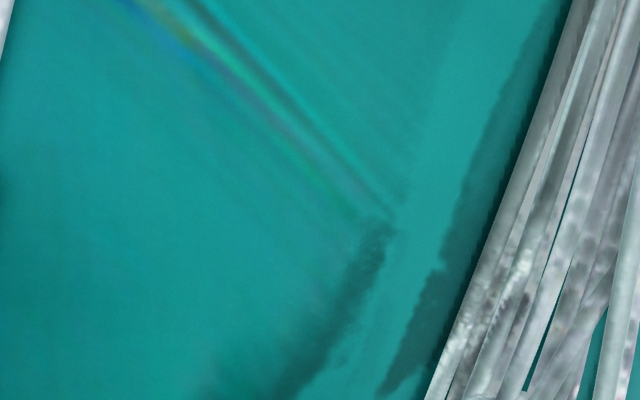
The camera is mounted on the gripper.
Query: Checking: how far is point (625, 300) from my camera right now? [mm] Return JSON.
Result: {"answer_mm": 179}
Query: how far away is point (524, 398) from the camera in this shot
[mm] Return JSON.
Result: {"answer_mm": 197}
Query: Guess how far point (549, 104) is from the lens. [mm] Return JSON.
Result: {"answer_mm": 180}
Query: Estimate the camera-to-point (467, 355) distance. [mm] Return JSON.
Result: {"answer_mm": 202}
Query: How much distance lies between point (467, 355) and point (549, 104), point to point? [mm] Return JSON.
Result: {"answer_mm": 63}
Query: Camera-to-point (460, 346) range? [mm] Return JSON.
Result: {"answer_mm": 200}
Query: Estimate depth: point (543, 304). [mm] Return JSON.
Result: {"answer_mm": 184}
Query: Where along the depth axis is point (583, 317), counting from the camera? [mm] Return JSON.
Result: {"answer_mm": 187}
